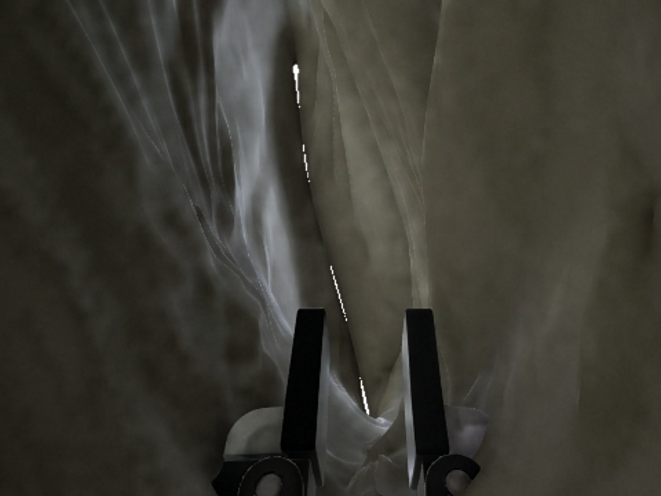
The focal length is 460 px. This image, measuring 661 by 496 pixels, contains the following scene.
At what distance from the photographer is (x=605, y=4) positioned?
0.228ft

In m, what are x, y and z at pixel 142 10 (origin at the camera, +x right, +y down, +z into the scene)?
(-0.077, -0.099, 0.199)

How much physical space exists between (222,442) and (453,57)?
112mm

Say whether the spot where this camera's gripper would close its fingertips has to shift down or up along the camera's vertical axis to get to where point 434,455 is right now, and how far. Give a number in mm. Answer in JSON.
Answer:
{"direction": "down", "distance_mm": 19}

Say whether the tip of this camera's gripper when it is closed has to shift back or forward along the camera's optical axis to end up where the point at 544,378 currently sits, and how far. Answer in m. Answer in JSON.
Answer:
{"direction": "back", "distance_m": 0.054}

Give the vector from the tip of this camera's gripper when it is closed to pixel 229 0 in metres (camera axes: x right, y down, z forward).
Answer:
(-0.093, -0.229, 0.269)

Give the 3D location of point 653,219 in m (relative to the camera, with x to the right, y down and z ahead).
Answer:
(0.044, -0.004, 0.059)

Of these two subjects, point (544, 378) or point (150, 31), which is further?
point (150, 31)

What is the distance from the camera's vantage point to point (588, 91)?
7.8 centimetres

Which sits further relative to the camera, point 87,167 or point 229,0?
point 229,0

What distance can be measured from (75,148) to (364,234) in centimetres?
39.9

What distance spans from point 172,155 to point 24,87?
0.350 feet

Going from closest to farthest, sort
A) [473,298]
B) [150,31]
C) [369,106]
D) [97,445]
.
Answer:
[97,445], [473,298], [150,31], [369,106]

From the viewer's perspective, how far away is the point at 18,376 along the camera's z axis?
2.59 inches

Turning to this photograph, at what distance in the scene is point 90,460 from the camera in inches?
2.62

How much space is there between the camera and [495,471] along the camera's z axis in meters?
0.07

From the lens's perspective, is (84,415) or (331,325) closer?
(84,415)

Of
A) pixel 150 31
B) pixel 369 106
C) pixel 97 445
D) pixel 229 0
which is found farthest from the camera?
pixel 229 0

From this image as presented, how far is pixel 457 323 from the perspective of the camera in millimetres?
144

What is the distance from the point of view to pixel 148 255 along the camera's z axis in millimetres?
114

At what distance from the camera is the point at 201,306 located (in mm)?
142

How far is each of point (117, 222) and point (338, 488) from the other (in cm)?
9.4

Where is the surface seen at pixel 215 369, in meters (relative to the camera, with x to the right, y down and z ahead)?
(-0.029, 0.032, 0.123)

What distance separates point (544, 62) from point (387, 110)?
7.26 inches

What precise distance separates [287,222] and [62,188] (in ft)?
1.29

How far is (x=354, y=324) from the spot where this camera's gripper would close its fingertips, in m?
0.40

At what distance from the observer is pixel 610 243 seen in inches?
2.43
